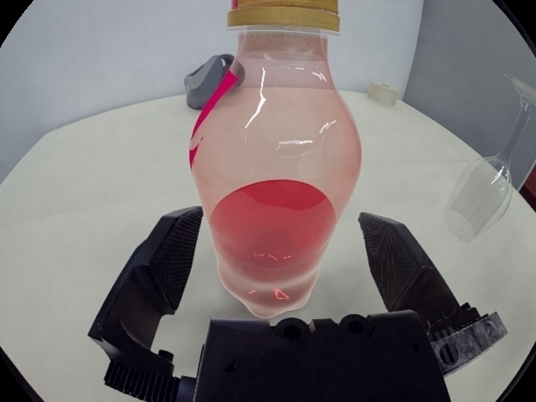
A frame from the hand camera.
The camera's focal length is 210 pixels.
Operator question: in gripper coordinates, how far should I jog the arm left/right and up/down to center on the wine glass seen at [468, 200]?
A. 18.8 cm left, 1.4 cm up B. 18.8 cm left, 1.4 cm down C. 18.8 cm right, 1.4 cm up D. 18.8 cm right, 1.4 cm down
D.
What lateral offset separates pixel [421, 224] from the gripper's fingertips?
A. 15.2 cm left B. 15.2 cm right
B.
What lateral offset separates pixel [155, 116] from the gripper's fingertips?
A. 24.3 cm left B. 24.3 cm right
A.
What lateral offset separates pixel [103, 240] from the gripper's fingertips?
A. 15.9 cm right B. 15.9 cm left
B.
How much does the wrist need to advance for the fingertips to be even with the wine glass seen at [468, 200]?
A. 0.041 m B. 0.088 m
A.
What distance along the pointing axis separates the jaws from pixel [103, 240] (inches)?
0.6 in.
